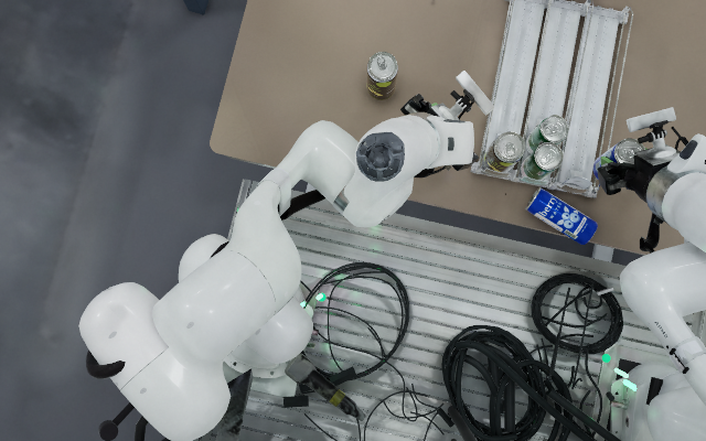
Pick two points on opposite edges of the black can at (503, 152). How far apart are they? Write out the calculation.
Actual size ≈ 5.7 cm
Edge pixels: (493, 142), (515, 164)
Size in the image = √((515 - 493)² + (164 - 142)²) = 31 px
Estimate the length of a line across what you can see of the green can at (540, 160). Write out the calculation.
Actual size ≈ 5.1 cm
Edge pixels: (531, 152), (551, 171)
Size in the image = √((551 - 531)² + (171 - 152)²) = 28 px
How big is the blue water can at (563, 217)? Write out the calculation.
Actual size ≈ 13.5 cm
Edge pixels: (531, 197), (592, 235)
Size in the image = √((592 - 531)² + (235 - 197)²) = 72 px
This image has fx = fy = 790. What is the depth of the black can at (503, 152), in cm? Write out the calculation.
Distance = focal length · actual size / size in the image = 790 · 5.7 / 31 = 145.3 cm
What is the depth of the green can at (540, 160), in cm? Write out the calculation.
Distance = focal length · actual size / size in the image = 790 · 5.1 / 28 = 143.9 cm
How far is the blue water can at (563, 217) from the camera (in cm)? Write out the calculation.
Distance = focal length · actual size / size in the image = 790 · 13.5 / 72 = 148.1 cm
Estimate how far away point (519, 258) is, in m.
1.67
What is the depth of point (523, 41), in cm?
157.3
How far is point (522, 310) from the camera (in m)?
1.65
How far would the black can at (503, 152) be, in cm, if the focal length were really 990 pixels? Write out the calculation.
Distance = focal length · actual size / size in the image = 990 · 5.7 / 31 = 182.0 cm
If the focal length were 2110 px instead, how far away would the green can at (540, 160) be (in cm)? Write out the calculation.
Distance = focal length · actual size / size in the image = 2110 · 5.1 / 28 = 384.3 cm
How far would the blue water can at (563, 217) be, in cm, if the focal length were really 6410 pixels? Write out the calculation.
Distance = focal length · actual size / size in the image = 6410 · 13.5 / 72 = 1201.9 cm
